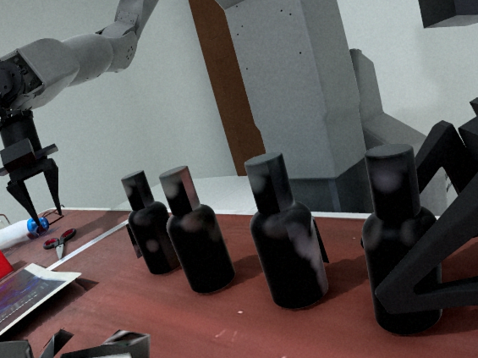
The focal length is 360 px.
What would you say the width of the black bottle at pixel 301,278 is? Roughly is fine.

about 0.04 m

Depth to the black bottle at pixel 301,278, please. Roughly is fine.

about 0.20 m

